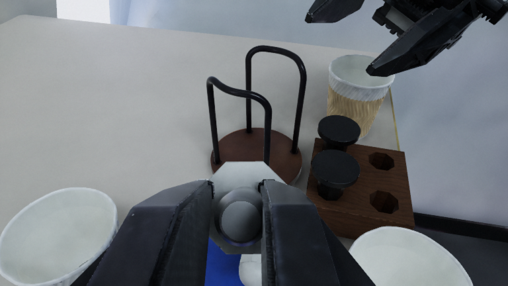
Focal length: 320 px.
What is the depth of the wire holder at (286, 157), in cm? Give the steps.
Actual span ≈ 9.6 cm
Edges: (209, 111), (301, 116)
Span in the image = √((301 - 209)² + (116 - 111)²) = 92 px
Distance from the camera = focal length × actual span / span in the image = 320 × 9.6 / 92 = 33.4 cm
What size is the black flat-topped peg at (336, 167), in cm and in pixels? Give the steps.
Actual span ≈ 4.2 cm
Edges: (316, 186), (350, 155)
Span in the image = √((350 - 316)² + (186 - 155)²) = 46 px
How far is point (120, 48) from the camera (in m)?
0.58
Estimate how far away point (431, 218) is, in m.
1.16
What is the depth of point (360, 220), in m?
0.28
